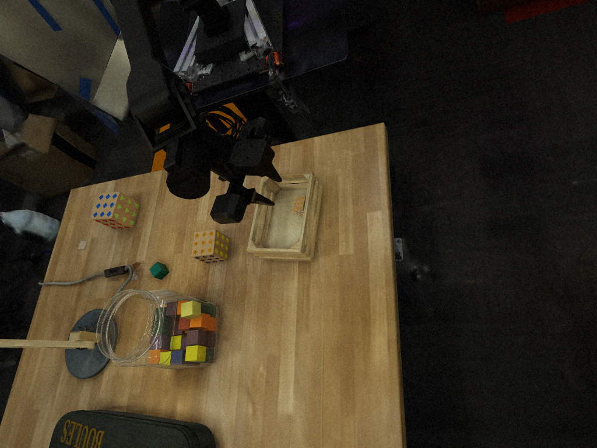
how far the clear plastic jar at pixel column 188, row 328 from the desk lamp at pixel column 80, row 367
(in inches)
approx. 14.3 inches

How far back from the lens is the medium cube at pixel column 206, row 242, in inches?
approx. 29.6 inches

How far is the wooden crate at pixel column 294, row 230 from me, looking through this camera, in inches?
approx. 29.1 inches

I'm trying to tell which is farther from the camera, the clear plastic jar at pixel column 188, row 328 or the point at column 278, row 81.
the point at column 278, row 81

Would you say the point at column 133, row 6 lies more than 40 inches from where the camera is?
no

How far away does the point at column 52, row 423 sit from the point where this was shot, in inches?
approx. 31.7 inches

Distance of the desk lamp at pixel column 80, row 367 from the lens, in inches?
approx. 32.3 inches

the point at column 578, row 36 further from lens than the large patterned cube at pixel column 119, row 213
yes

